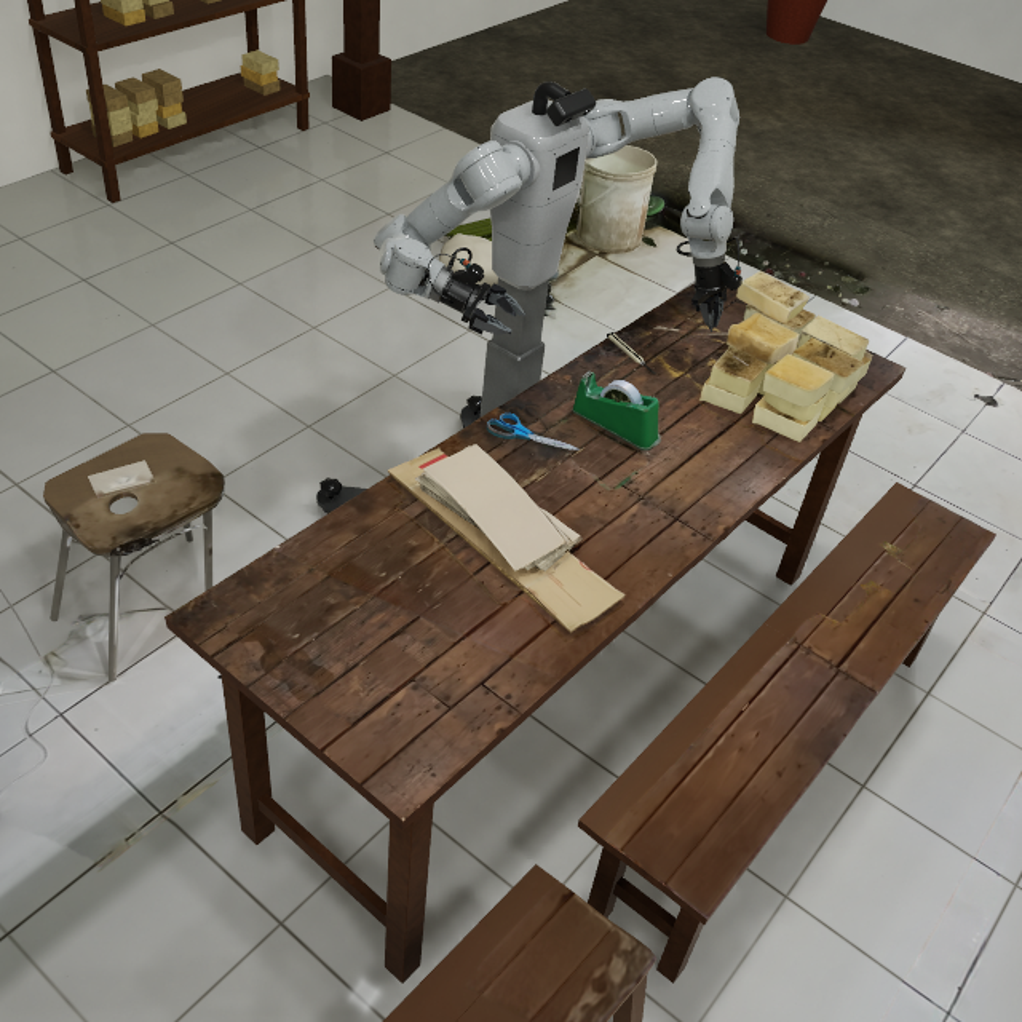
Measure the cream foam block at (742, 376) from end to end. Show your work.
Real size: about 11.5 cm
Opposite edges: (715, 363), (759, 384)
Size in pixels = sqrt((759 - 715)^2 + (384 - 363)^2) = 49 px
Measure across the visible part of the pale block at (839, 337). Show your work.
Real size: about 15.6 cm
Opposite edges: (803, 330), (868, 343)
Size in pixels = sqrt((868 - 803)^2 + (343 - 330)^2) = 66 px
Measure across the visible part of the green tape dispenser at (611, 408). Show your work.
Real size: about 20.1 cm
Opposite edges: (576, 394), (657, 427)
Size in pixels = sqrt((657 - 576)^2 + (427 - 394)^2) = 87 px
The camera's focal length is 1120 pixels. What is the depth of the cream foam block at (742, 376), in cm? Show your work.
Depth = focal length * real size / size in pixels = 1120 * 11.5 / 49 = 262.9 cm
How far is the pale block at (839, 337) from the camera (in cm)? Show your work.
Depth = focal length * real size / size in pixels = 1120 * 15.6 / 66 = 264.7 cm
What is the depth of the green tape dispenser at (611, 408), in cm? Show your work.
Depth = focal length * real size / size in pixels = 1120 * 20.1 / 87 = 258.8 cm
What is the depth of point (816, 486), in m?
3.061
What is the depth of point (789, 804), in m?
2.220
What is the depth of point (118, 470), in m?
2.790
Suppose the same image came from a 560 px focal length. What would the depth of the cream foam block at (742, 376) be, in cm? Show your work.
Depth = focal length * real size / size in pixels = 560 * 11.5 / 49 = 131.4 cm
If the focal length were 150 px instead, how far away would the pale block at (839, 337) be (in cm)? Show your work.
Depth = focal length * real size / size in pixels = 150 * 15.6 / 66 = 35.5 cm
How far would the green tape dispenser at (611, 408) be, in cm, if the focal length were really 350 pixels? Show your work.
Depth = focal length * real size / size in pixels = 350 * 20.1 / 87 = 80.9 cm
